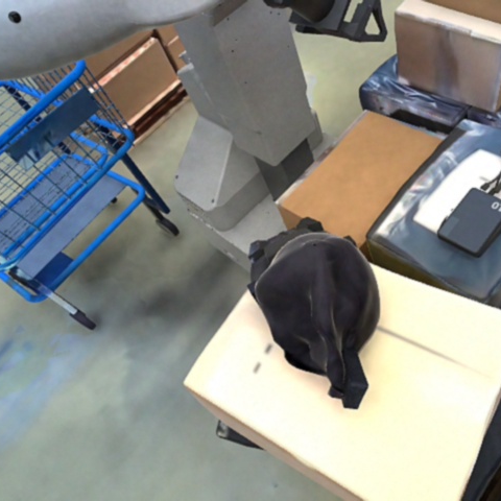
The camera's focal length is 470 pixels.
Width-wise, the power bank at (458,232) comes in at 7.6 cm.
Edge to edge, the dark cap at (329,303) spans 15.4 cm.
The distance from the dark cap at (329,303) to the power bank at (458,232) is 29.6 cm.
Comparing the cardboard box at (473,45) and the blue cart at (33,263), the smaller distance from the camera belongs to the cardboard box.
